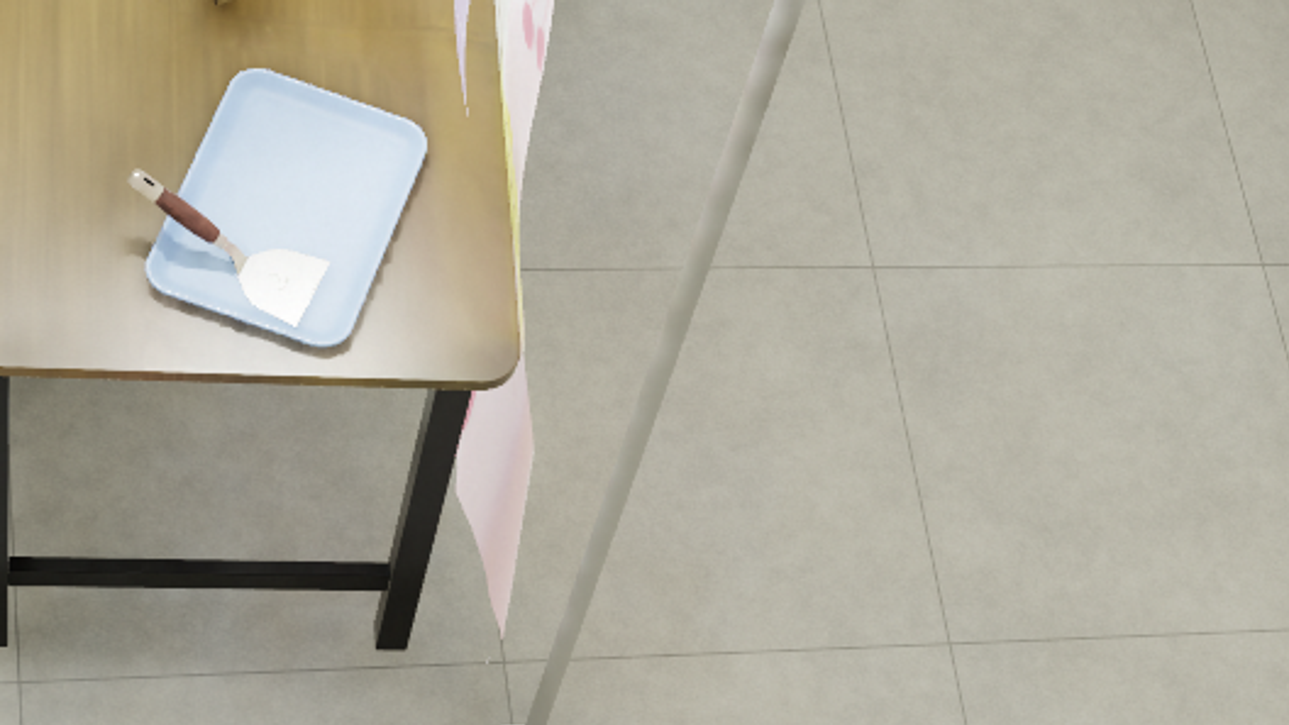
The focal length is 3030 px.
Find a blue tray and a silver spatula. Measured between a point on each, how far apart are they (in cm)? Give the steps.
Blue tray: pixel (364, 162), depth ≈ 327.2 cm
Silver spatula: pixel (267, 286), depth ≈ 316.6 cm
Difference in the image plane ≈ 16.9 cm
Depth difference = 327.2 − 316.6 = 10.6 cm
Straight-line distance = √(difference in the image plane² + depth difference²) = √(16.9² + 10.6²) = 19.9 cm
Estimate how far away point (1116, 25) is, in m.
4.610
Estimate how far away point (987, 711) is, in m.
3.984
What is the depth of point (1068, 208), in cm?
441.9
